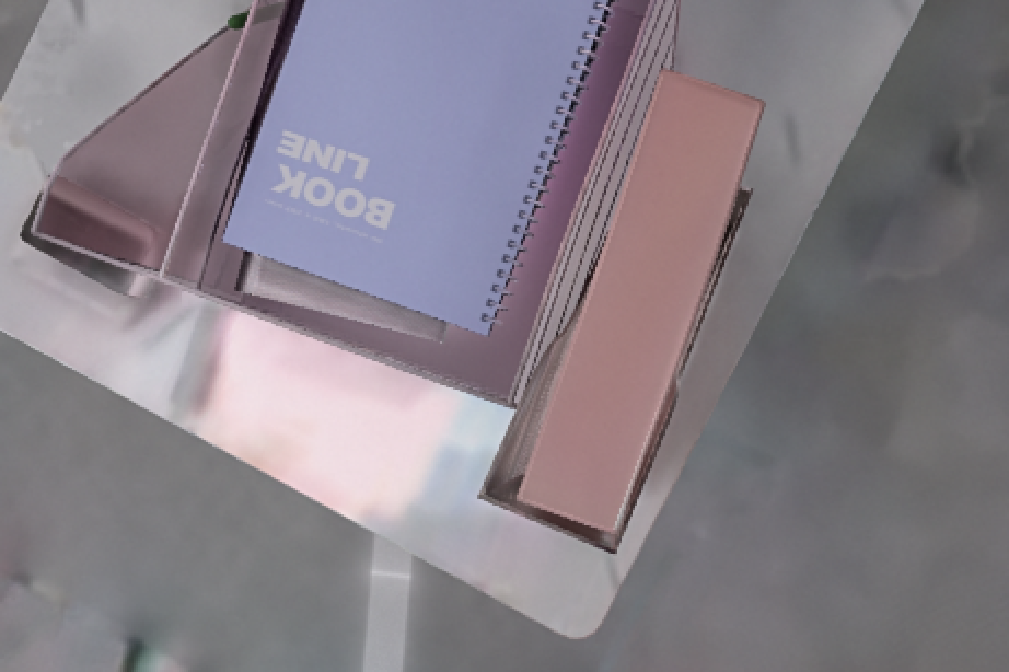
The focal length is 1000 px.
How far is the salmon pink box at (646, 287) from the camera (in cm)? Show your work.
Physical size ≈ 24.2 cm
Opposite edges: (569, 518), (715, 84)
Size in pixels = √((715 − 569)² + (518 − 84)²) = 458 px
Depth = focal length × physical size / size in pixels = 1000 × 24.2 / 458 = 52.8 cm
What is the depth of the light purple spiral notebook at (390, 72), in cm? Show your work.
Physical size ≈ 18.0 cm
Opposite edges: (293, 38), (562, 134)
Size in pixels = √((562 − 293)² + (134 − 38)²) = 286 px
Depth = focal length × physical size / size in pixels = 1000 × 18.0 / 286 = 62.9 cm
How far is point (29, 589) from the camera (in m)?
1.712
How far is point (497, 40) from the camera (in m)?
0.612
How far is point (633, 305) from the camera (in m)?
0.534
